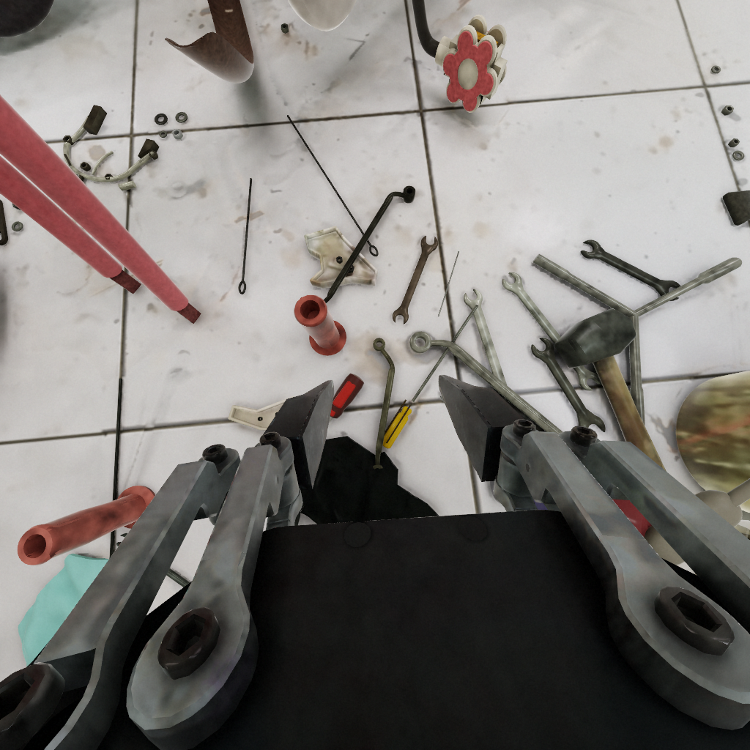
In the image from the wrist camera, what shift lines the gripper up on the dirty white bracket located at (335, 253) in inches? Roughly is fine.
left by 2 and up by 3

Check whether point (75, 198) lies right of the TCP. True or false?
false

What lateral offset do the fingertips have to make up to be aligned with the red grip located at (321, 326) in inches? Roughly is fine.
left by 2

How far ahead of the fingertips, in the direction they point, is point (75, 198) in inches? Roughly is fine. Number only.
3

Checking alignment with the red handled screwdriver located at (348, 388): does the arm go left or right?
left

Which way to point (123, 281) from the tool tip, left or right?
left

how much do we shift the wrist sideways to center the fingers on point (441, 357)
[inches] Roughly is fine.
right by 3

